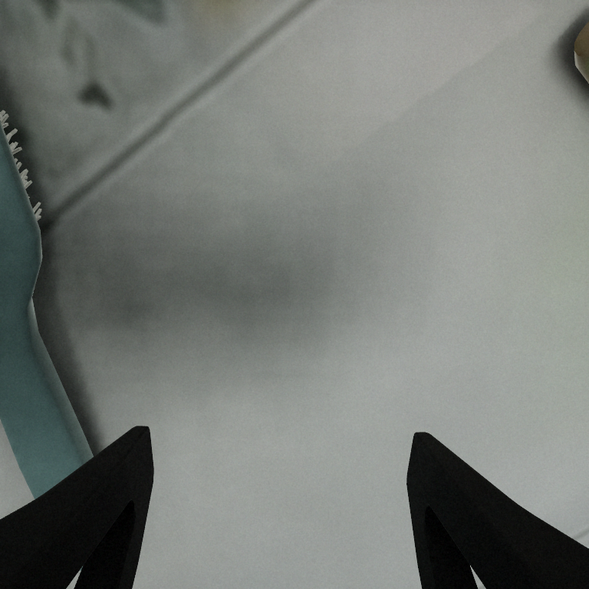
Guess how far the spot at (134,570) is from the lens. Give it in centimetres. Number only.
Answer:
10.4
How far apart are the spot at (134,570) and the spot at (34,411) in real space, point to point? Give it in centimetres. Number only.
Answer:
7.7
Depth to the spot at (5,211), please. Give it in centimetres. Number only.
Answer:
13.2
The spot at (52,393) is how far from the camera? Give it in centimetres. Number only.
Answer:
16.2
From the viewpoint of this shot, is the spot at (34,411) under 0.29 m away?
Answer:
yes
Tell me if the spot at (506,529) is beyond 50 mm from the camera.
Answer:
yes
